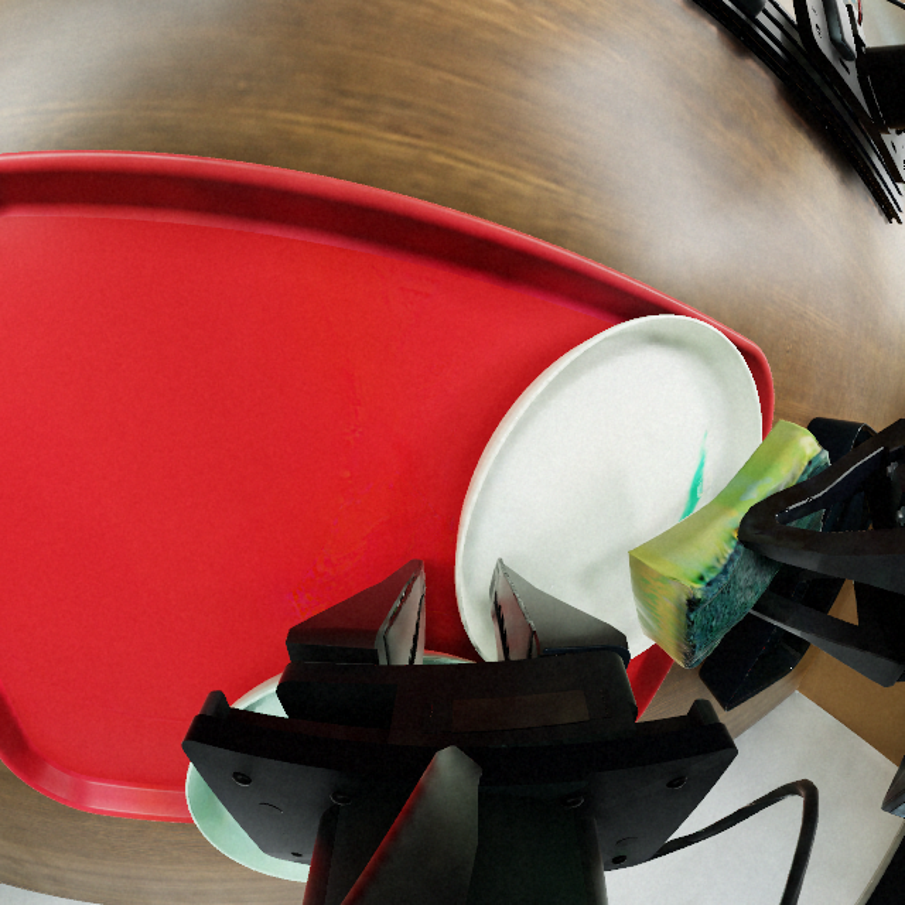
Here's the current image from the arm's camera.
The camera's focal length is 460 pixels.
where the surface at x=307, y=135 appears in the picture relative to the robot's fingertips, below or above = above
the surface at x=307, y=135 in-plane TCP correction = left 0.048 meters; up 0.152 meters
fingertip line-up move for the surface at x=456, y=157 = left 0.001 meters; up 0.146 meters
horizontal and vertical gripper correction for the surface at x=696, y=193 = right 0.115 meters; up 0.155 meters
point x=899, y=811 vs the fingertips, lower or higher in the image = lower
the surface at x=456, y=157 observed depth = 0.133 meters
